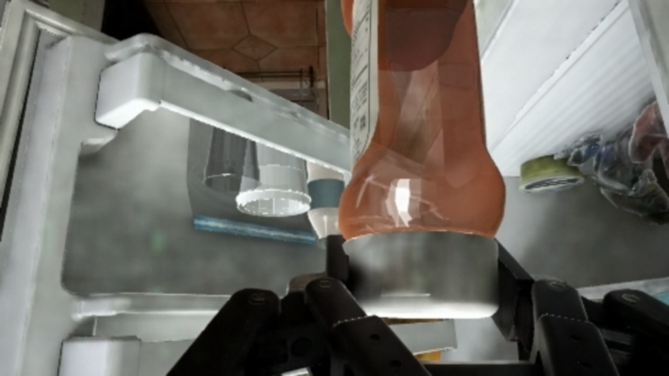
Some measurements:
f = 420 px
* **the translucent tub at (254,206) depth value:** 55.6 centimeters
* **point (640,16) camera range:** 25.1 centimeters
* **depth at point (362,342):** 8.9 centimeters
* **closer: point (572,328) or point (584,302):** point (572,328)
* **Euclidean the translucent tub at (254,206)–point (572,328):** 48.7 centimeters
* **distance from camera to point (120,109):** 37.5 centimeters
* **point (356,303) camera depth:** 11.0 centimeters
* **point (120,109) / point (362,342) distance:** 36.1 centimeters
